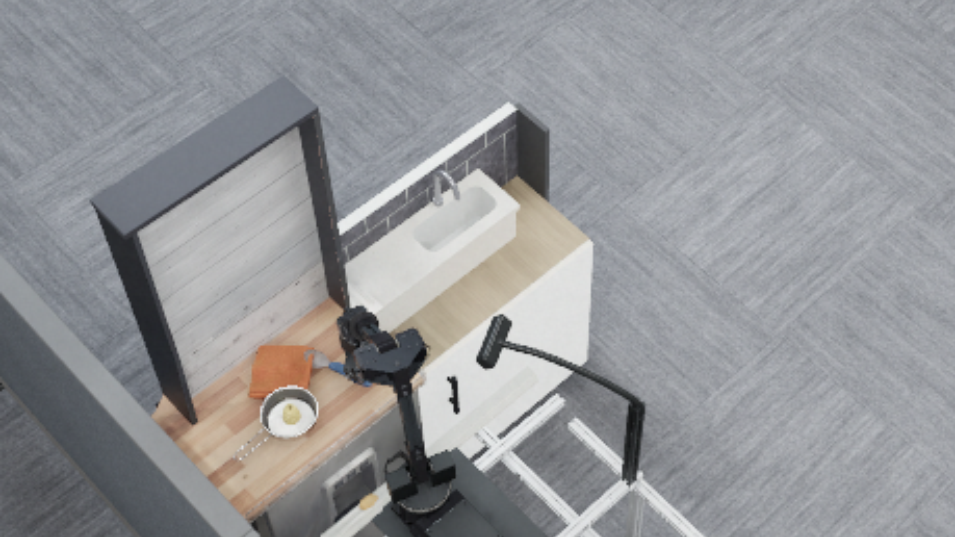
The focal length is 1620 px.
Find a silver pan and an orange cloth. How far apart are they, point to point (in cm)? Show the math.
Silver pan: at (275, 408), depth ≈ 277.2 cm
Orange cloth: at (284, 361), depth ≈ 282.1 cm
Offset across the image ≈ 7.6 cm
Depth offset = 282.1 - 277.2 = 4.9 cm
Straight-line distance = √(offset across the image² + depth offset²) = √(7.6² + 4.9²) = 9.0 cm
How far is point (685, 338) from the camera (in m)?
3.611
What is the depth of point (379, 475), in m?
2.972
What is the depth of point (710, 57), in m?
4.111
